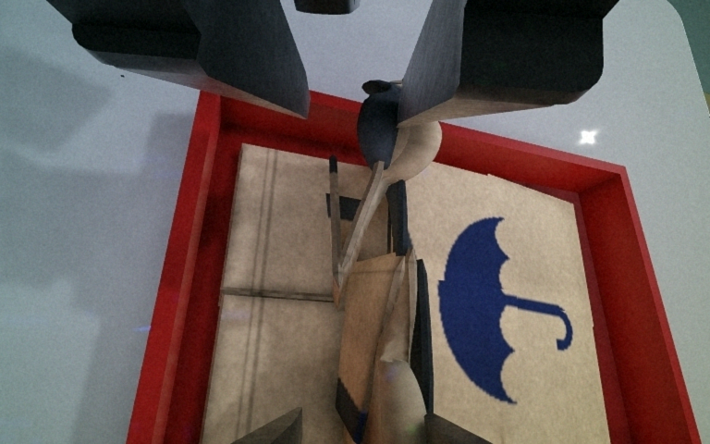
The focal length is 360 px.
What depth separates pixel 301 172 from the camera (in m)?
0.21

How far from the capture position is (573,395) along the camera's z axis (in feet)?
0.67

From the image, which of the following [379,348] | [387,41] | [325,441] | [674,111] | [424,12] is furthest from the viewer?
[674,111]

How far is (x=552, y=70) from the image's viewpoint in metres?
0.07

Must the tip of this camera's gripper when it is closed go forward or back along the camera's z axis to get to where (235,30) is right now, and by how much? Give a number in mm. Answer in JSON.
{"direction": "back", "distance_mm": 24}

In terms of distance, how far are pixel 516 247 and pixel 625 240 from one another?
0.09 meters

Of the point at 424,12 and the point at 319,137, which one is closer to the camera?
the point at 319,137

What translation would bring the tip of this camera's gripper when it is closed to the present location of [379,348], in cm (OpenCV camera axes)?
(0.8, -1.5, 2.0)

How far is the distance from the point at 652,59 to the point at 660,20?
0.296ft

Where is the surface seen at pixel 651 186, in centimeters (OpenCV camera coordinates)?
(27.5, -3.3, 33.3)

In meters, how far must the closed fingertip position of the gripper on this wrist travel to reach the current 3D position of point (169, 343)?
0.08

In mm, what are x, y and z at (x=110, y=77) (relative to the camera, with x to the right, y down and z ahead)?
(-137, -81, 202)

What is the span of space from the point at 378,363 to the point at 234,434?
0.08 metres

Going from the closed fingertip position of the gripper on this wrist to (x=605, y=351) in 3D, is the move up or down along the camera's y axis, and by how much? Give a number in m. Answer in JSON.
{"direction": "down", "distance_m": 0.026}

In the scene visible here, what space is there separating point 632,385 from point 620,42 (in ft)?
1.22

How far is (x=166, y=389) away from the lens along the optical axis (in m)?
0.14

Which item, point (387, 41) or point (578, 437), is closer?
point (578, 437)

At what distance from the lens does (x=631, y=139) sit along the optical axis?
0.35 m

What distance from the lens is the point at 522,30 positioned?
75 mm

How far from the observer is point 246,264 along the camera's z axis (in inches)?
7.05

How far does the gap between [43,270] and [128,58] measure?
13.7cm

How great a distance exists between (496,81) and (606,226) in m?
0.25

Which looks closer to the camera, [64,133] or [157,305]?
[157,305]

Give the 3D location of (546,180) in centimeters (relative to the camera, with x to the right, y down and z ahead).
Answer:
(14.5, -3.1, 27.1)

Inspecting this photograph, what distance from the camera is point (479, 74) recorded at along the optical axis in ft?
0.24

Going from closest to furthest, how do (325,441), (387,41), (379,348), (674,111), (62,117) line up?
(379,348)
(325,441)
(62,117)
(387,41)
(674,111)

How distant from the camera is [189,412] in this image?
159 mm
